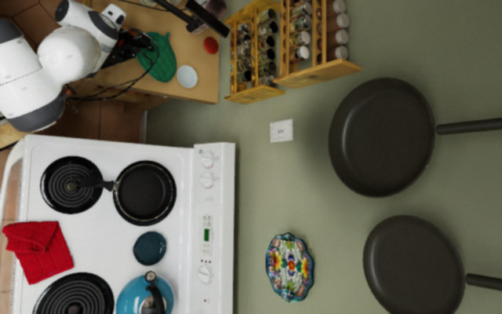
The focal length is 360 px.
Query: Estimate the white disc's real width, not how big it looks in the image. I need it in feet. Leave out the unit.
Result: 0.3
